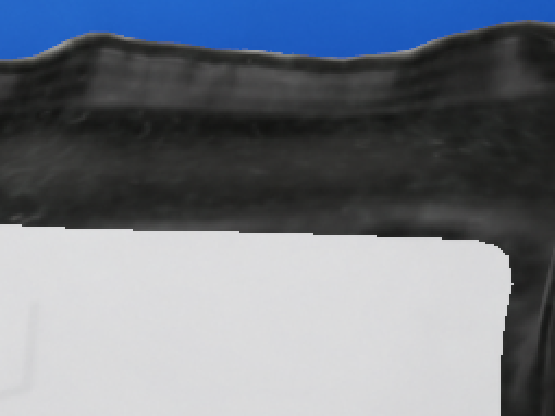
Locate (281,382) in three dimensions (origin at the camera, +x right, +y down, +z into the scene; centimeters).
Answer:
(0.0, 1.5, 11.8)

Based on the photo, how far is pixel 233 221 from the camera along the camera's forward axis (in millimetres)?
127

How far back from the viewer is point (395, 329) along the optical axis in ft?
0.393

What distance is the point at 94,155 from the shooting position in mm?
139

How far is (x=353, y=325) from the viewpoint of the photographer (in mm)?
120

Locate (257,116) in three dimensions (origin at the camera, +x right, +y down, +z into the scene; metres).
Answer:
(-0.002, -0.010, 0.145)

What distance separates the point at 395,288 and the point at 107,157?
0.111 feet

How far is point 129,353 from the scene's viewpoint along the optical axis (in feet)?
0.396

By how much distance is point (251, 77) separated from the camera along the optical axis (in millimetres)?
148

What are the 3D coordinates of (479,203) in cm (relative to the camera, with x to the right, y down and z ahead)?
(1.8, 0.0, 12.6)

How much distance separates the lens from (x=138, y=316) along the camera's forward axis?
0.122 meters

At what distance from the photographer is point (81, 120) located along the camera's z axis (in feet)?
0.483

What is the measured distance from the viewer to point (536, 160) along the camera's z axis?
130 millimetres

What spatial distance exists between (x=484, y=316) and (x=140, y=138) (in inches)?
1.68

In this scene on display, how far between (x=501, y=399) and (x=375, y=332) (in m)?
0.012

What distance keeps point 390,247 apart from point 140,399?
0.085 feet
